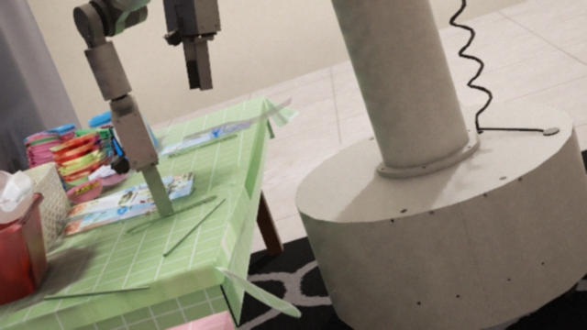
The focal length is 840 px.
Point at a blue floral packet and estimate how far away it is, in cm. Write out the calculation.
Pixel: (191, 137)
Endpoints: (163, 151), (288, 105)
Size in pixels = sqrt((288 - 163)^2 + (151 - 105)^2) = 133 px
Real size ≈ 29.7 cm
Depth = focal length * real size / size in pixels = 840 * 29.7 / 133 = 187.6 cm
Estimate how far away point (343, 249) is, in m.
1.37
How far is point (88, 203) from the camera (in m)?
1.54
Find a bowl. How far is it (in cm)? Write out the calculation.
Pixel: (75, 146)
Endpoints: (54, 153), (99, 136)
Size in pixels = sqrt((99 - 54)^2 + (153 - 136)^2) = 48 px
Real size ≈ 10.2 cm
Depth = focal length * real size / size in pixels = 840 * 10.2 / 48 = 178.5 cm
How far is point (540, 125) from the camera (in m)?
1.46
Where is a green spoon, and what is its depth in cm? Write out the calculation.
Pixel: (126, 233)
Endpoints: (123, 235), (215, 195)
Size in pixels = sqrt((215 - 123)^2 + (235 - 195)^2) = 100 px
Real size ≈ 16.4 cm
Depth = focal length * real size / size in pixels = 840 * 16.4 / 100 = 137.8 cm
